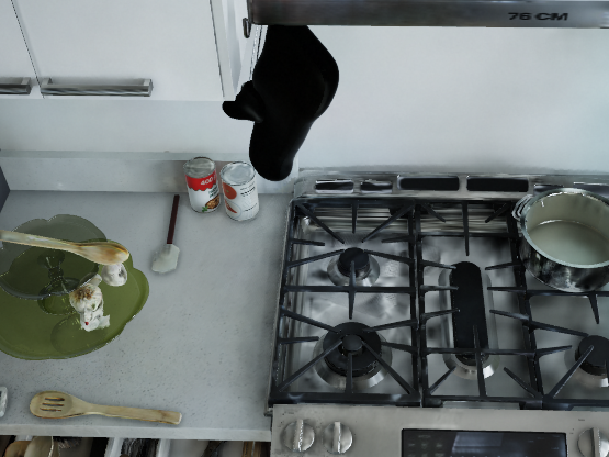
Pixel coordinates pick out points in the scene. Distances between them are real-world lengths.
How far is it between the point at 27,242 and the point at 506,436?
3.049 feet

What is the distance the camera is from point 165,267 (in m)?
1.814

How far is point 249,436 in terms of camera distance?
5.100ft

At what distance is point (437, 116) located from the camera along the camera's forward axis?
180.7cm

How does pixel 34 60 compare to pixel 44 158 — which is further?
pixel 44 158

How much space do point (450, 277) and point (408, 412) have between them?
14.63 inches

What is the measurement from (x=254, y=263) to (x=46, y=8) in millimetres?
722

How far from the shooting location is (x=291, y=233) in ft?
5.953

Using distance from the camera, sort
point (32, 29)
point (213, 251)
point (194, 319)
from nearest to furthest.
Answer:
point (32, 29)
point (194, 319)
point (213, 251)

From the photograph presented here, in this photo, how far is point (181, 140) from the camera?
6.245 ft

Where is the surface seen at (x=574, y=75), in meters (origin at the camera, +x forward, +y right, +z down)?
(1.705, 0.554, -0.315)

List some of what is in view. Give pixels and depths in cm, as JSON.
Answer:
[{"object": "metal pot", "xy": [556, 245], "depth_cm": 174.7}, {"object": "black oven mitt", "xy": [282, 86], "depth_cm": 133.0}, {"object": "range knob", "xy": [591, 438], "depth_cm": 144.9}, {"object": "scalloped glass dish", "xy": [23, 278], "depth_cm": 151.2}, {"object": "stove grate", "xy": [308, 205], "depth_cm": 188.3}]

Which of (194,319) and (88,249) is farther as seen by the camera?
(194,319)

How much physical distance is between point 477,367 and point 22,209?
43.20 inches

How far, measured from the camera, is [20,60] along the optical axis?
4.497ft

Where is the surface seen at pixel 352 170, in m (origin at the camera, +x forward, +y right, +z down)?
(1.936, 0.111, -0.133)

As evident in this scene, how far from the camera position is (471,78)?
68.07 inches

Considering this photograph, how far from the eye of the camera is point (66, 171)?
1.960 m
